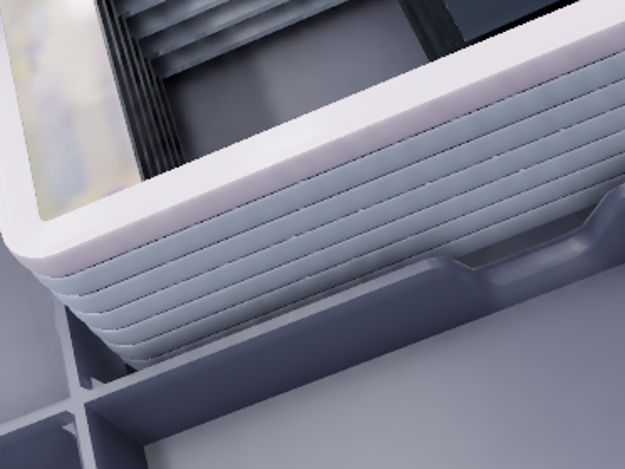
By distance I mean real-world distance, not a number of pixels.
Q: distance from the spot at (14,275) to the spot at (374,419)?
A: Approx. 9.0 centimeters.
Q: Depth comparison between the spot at (302,178) and the spot at (14,275): which is farther?
A: The spot at (14,275).
Q: Range to the spot at (490,429)?
A: Approx. 18.3 centimeters.
Q: Is the spot at (599,404) less than 42 centimeters out from the lens?
A: Yep.
Q: I want to know how far the spot at (500,119) is from the camera.
A: Approx. 16.8 centimeters.
